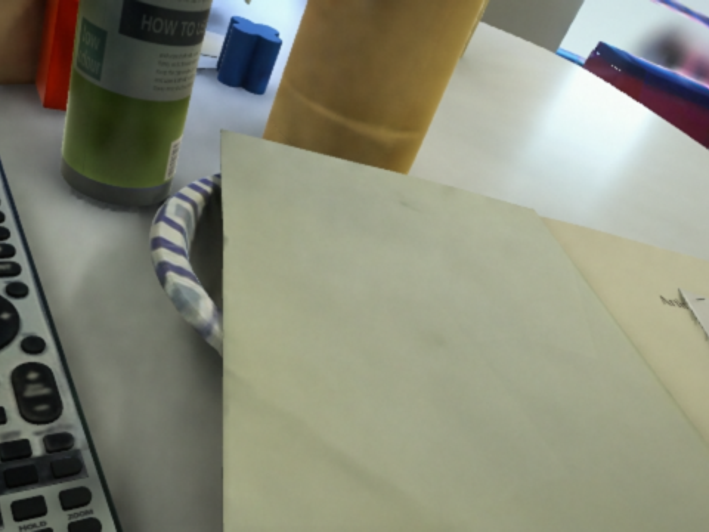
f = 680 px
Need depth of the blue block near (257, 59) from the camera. 18.6 inches
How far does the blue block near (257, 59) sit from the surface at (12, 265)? 11.5 inches
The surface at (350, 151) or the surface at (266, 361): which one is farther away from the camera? the surface at (350, 151)
